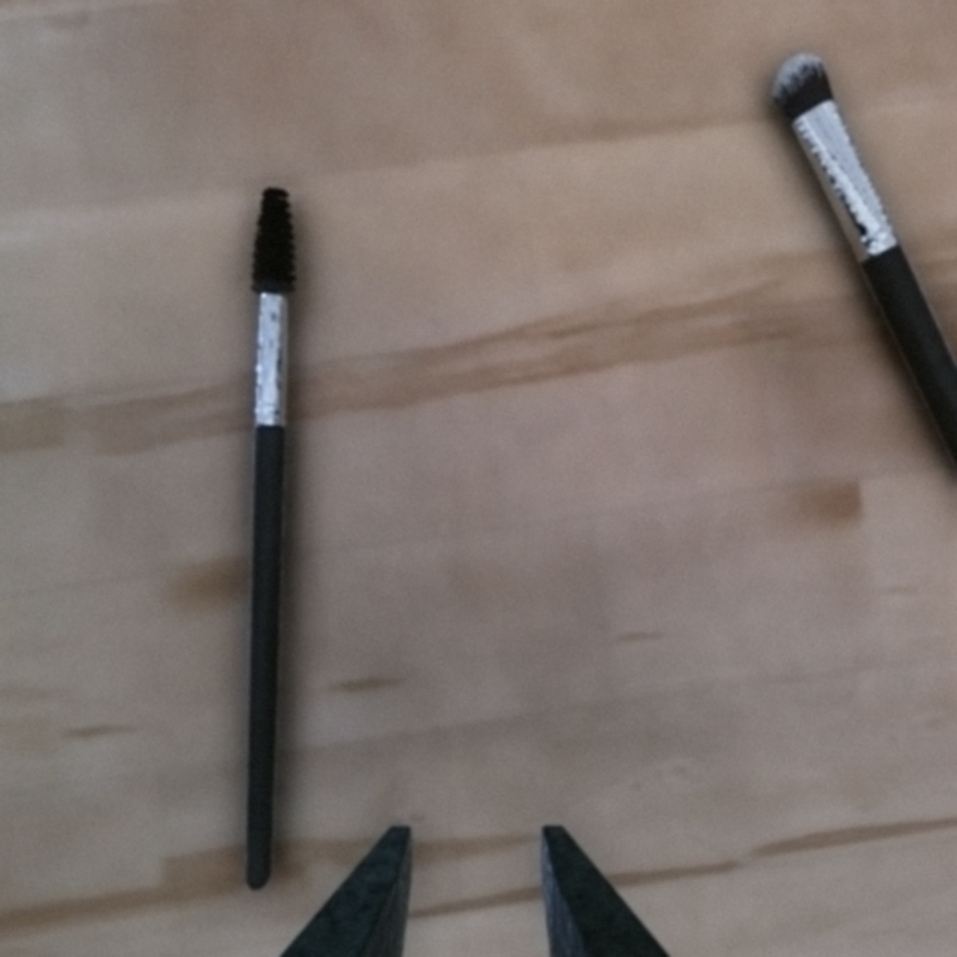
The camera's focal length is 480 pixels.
* **gripper move toward the makeup brush at pixel [271, 438]:** 45 mm left / 81 mm up / 13 mm forward
* **wrist-cam gripper alignment to point [821, 408]:** 83 mm right / 89 mm up
* **lateral and vertical fingertip move to point [643, 456]:** 40 mm right / 78 mm up
* **point [836, 742] side relative to gripper (left/right):** right
* **fingertips to point [821, 408] along approach axis:** 23 mm
* **point [836, 742] camera range:** 114 mm
